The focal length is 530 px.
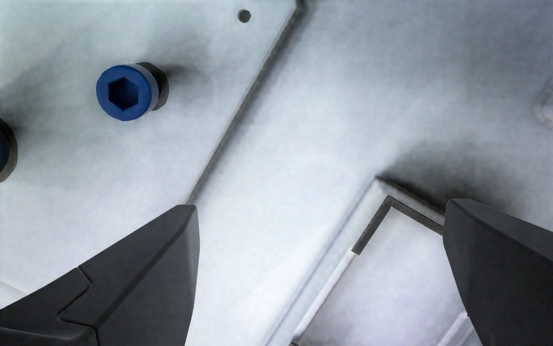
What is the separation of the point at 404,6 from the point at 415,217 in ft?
0.19

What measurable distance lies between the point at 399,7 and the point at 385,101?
25mm

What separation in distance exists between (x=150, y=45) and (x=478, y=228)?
0.300ft

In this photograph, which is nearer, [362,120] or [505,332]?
[505,332]

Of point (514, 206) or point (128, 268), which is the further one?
point (514, 206)

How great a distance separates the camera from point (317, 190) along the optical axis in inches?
6.13

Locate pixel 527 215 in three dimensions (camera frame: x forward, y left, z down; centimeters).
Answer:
(15.7, -7.4, 1.2)

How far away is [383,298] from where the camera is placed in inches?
6.40

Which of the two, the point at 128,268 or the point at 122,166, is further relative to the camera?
the point at 122,166

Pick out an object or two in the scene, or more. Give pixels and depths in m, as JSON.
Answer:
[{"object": "small blue bolt", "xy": [138, 89], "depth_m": 0.122}]

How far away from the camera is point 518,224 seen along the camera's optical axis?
9.2cm

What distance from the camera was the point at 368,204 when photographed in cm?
14.6

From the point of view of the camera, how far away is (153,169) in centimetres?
14.6

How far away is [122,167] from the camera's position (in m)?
0.14

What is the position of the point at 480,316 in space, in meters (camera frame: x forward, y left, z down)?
(0.096, -0.037, 0.026)

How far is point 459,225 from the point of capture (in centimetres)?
10.3

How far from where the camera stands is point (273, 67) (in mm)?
147
